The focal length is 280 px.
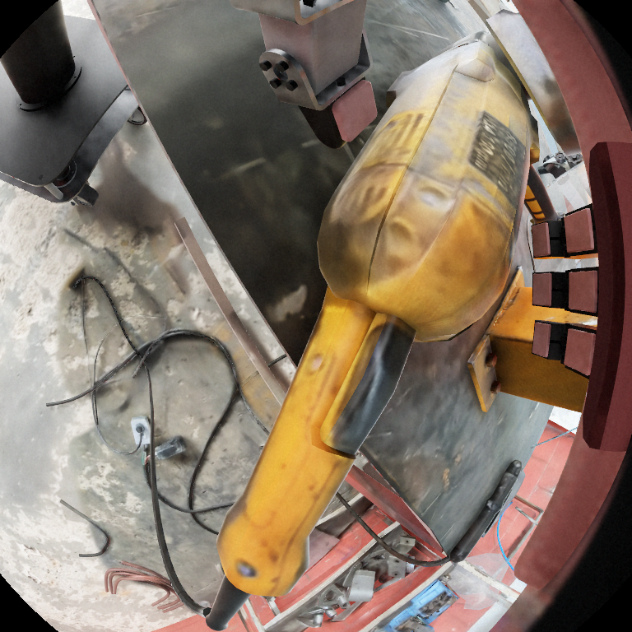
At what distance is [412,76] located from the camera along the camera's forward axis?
0.489 ft

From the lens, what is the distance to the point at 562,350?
0.463ft

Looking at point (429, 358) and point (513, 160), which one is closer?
point (513, 160)

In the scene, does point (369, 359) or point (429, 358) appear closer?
point (369, 359)

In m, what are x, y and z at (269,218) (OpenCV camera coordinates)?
(-0.026, -0.055, 0.151)

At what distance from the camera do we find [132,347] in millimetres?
839

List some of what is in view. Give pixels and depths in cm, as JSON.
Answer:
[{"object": "yellow angle grinder", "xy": [443, 138], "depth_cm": 10.1}, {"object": "black cable", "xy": [393, 553], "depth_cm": 43.1}, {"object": "black cabled handle", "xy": [485, 524], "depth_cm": 33.8}, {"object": "blue bin", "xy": [434, 596], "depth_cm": 63.0}, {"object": "black power cord", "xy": [156, 509], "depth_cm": 25.5}]

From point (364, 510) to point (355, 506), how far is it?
0.097 m

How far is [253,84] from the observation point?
5.31 inches

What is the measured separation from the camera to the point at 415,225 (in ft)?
0.318

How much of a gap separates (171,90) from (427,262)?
0.556 ft

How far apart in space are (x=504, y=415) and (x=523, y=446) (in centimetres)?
22.2

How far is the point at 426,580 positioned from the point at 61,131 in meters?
1.864

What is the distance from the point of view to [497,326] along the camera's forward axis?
266 mm

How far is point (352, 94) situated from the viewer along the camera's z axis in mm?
79

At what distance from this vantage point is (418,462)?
237 millimetres

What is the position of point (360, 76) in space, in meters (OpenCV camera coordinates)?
(0.017, -0.090, 0.078)

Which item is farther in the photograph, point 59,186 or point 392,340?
point 59,186
